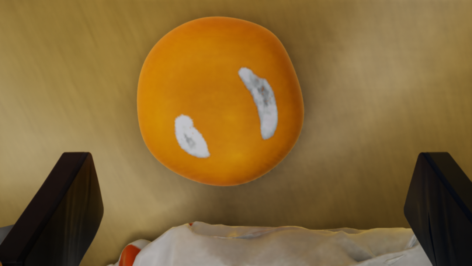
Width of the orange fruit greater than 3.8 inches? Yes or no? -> no
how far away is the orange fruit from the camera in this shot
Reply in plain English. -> 6.4 inches or so.
